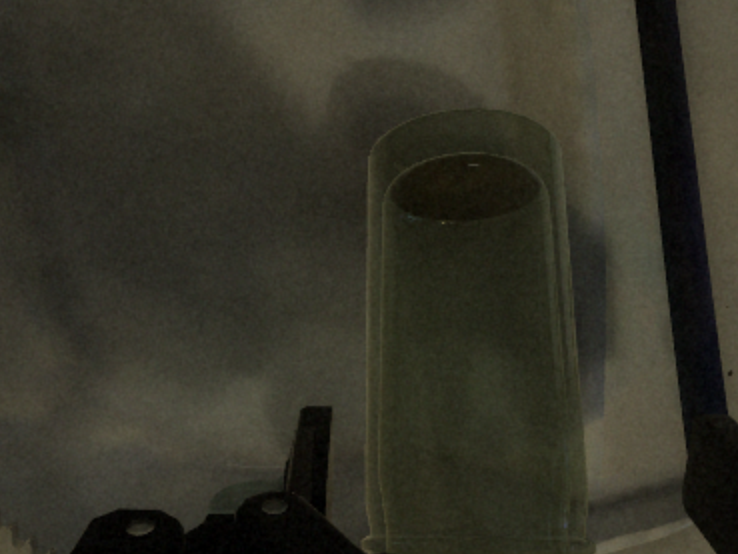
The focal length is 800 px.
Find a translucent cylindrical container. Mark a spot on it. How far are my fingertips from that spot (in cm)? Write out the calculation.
Where the fingertips would meet: pixel (502, 434), depth ≈ 17.0 cm
Translucent cylindrical container: pixel (491, 329), depth ≈ 15.0 cm
Ahead = object depth − fingertip depth = 15.0 − 17.0 = -2.0 cm
Right of the fingertips ≈ -0.6 cm
Down from the fingertips ≈ -2.3 cm
Distance = √(ahead² + right² + down²) = √((-2.0)² + (-0.6)² + (-2.3)²) = 3.1 cm
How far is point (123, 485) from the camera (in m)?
0.19
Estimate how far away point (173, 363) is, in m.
0.20
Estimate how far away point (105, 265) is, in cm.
20.2
